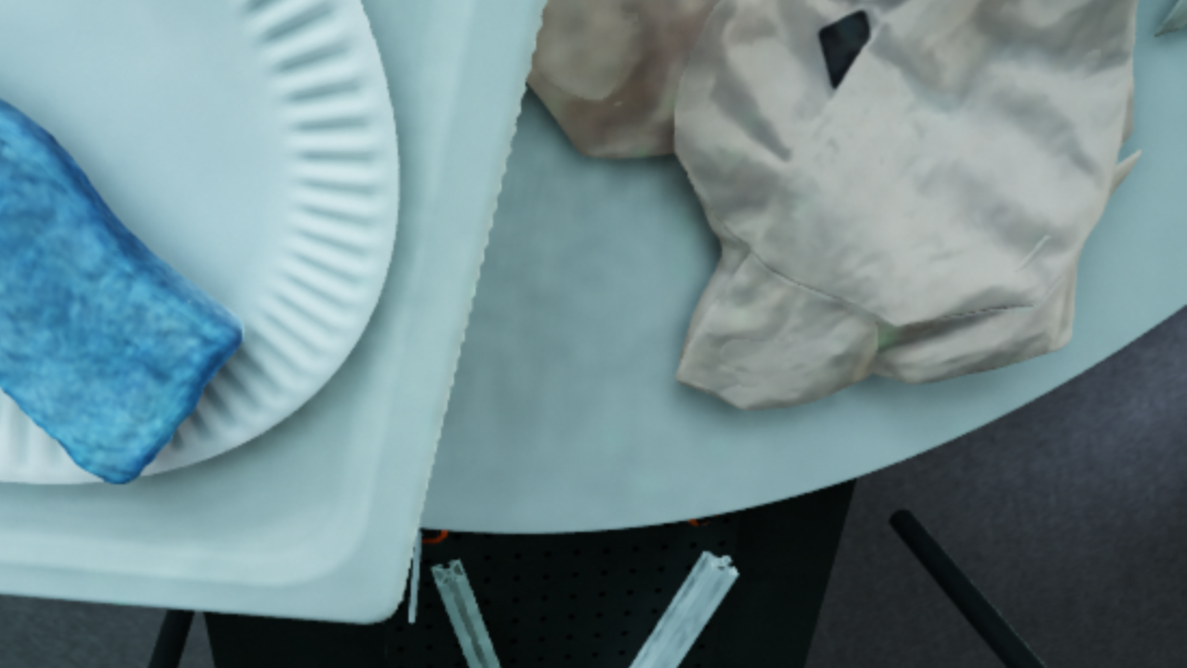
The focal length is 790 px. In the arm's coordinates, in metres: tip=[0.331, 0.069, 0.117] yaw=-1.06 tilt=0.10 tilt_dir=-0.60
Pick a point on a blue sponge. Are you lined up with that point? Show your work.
Blue sponge: pixel (37, 292)
Where the gripper would land: (481, 244)
Gap right in the image ≈ -0.125 m
Gap up in the image ≈ -0.004 m
Image right, in the arm's axes = (cos(yaw), sin(yaw)) = (cos(-1.06), sin(-1.06)) = (0.489, -0.872)
Image up, in the arm's axes = (-sin(yaw), cos(yaw)) = (0.872, 0.489)
Move = gap right × image right + gap up × image up = -0.125 × (0.489, -0.872) + (-0.004) × (0.872, 0.489) = (-0.065, 0.107) m
Goal = tip + move = (0.331, 0.069) + (-0.065, 0.107) = (0.266, 0.176) m
Length of the move = √((-0.065)² + 0.107²) = 0.125 m
Lined up (within 0.02 m)? 0.125 ≥ 0.02, so no
